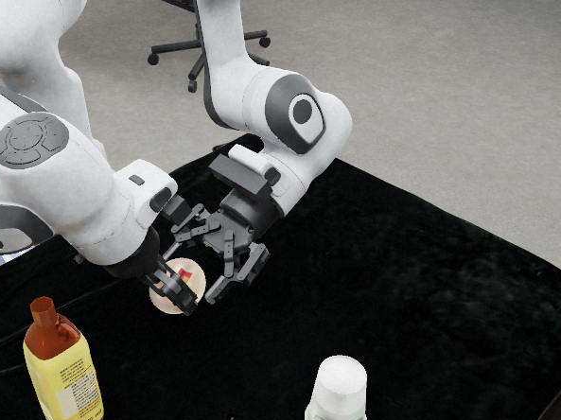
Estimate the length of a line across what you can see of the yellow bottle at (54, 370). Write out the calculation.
Physical size ≈ 7.0 cm
Edges: (31, 378), (91, 358)
Size in the image = √((91 − 31)² + (378 − 358)²) = 63 px
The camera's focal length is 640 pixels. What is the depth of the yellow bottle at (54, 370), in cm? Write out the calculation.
Depth = focal length × physical size / size in the image = 640 × 7.0 / 63 = 71.1 cm
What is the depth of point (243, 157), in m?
0.840
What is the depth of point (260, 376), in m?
0.827
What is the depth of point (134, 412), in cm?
79.0
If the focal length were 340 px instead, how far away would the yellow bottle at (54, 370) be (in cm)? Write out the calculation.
Depth = focal length × physical size / size in the image = 340 × 7.0 / 63 = 37.8 cm
